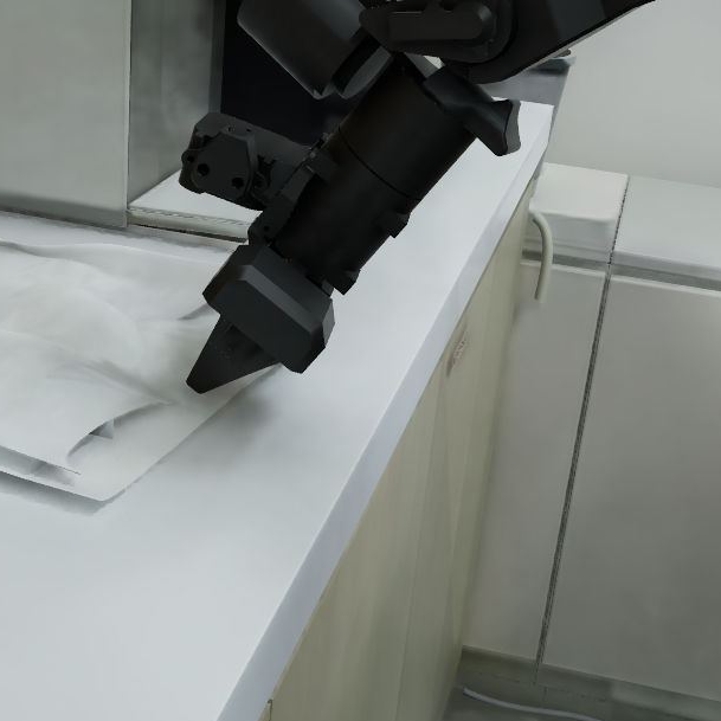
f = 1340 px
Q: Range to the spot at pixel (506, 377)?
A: ~177 cm
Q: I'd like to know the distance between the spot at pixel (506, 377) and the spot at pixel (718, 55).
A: ~60 cm
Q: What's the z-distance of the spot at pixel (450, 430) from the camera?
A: ~122 cm
